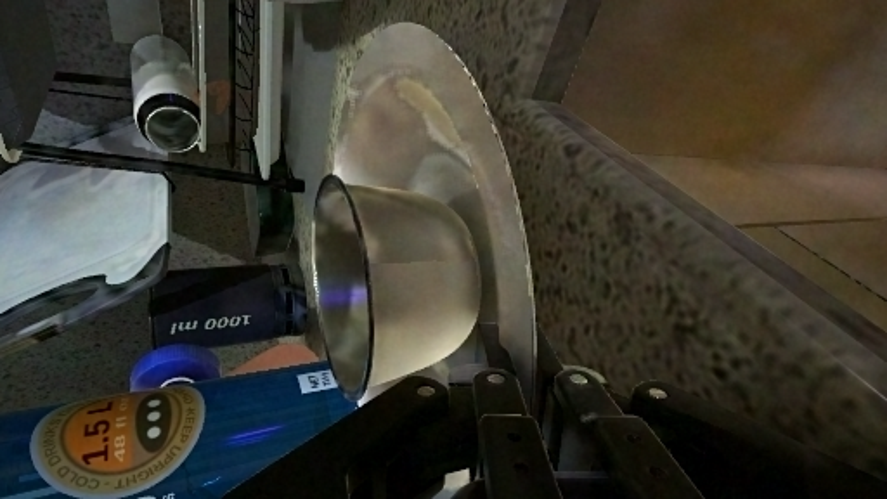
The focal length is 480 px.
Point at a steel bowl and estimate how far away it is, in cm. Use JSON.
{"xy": [378, 314], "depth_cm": 18.1}
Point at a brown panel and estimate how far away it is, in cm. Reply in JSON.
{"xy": [848, 252], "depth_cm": 26.8}
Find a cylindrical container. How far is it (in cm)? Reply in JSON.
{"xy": [168, 130], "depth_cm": 58.1}
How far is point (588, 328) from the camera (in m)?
0.183
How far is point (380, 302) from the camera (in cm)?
18.1
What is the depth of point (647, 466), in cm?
8.6
